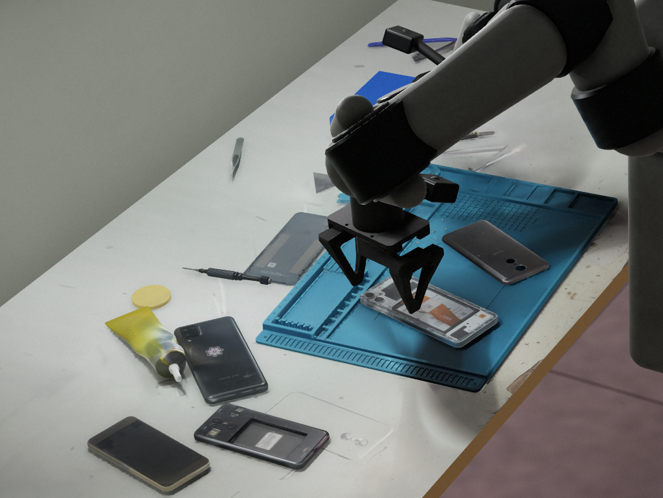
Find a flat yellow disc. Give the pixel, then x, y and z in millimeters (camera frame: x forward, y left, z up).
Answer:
(153, 294), at (2768, 224, -57)

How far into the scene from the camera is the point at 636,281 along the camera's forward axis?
2.325 metres

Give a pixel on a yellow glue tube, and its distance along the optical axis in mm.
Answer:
(151, 329), 2666 mm

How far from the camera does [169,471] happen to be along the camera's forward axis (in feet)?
8.039

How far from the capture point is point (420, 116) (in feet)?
6.566

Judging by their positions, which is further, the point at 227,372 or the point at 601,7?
the point at 227,372

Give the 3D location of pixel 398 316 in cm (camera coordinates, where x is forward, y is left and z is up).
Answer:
(267.1, -8.1, -8.2)

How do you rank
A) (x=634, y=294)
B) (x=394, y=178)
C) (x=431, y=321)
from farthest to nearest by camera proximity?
(x=431, y=321) > (x=634, y=294) > (x=394, y=178)

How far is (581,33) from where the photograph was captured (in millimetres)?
2054

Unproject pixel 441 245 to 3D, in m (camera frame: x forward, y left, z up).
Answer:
(2.817, -0.140, 0.005)

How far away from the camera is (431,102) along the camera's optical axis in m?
2.005

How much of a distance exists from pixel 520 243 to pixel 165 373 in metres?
0.504

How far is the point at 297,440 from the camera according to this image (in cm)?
248.7

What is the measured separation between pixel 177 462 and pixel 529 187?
708 millimetres

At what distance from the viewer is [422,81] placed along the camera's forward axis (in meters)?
2.024

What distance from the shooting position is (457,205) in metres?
2.898

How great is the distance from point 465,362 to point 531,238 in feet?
0.929

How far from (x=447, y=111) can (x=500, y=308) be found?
0.712 m

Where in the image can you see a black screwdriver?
(226,275)

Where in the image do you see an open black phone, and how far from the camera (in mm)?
[240, 438], 2500 mm

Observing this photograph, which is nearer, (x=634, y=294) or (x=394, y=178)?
(x=394, y=178)
